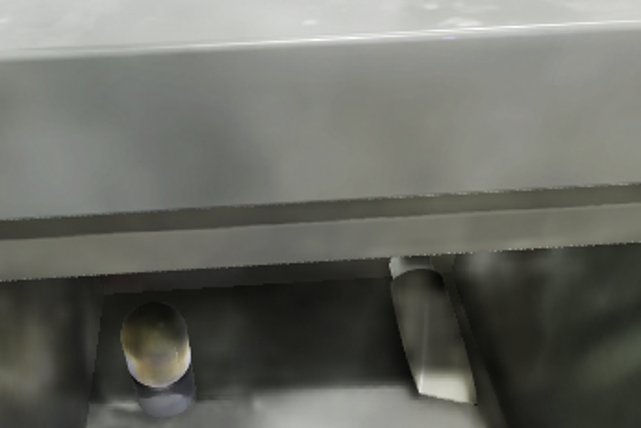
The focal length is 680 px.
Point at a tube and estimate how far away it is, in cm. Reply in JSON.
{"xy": [439, 373], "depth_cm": 38.1}
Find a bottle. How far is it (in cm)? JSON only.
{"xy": [165, 347], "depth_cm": 34.0}
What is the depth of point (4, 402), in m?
0.254
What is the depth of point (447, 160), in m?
0.125
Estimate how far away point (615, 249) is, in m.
0.257
